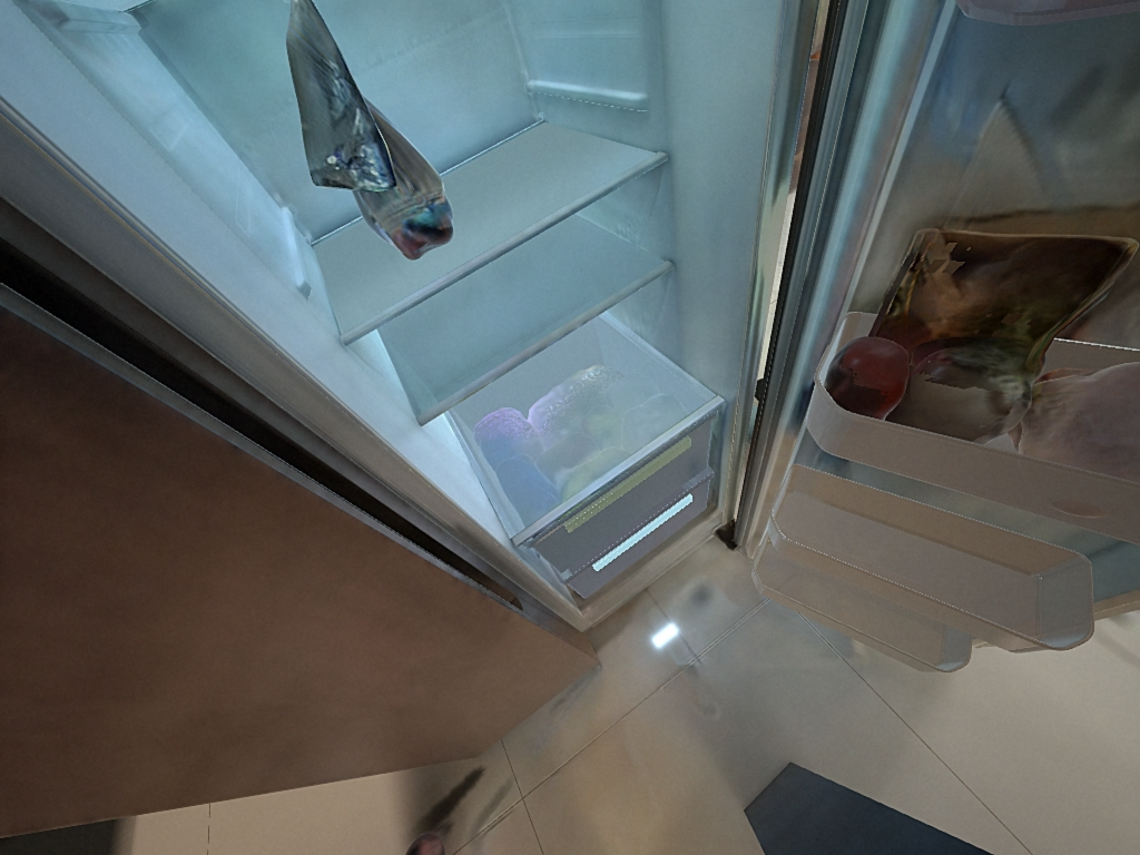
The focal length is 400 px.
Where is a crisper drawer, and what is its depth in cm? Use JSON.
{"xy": [621, 511], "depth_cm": 79.3}
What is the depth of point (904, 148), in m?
0.317
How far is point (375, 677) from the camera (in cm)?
45.5
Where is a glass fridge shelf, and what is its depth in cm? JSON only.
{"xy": [492, 185], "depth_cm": 57.8}
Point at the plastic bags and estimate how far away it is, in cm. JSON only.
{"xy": [387, 158], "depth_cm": 37.7}
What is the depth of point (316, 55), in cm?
36.9
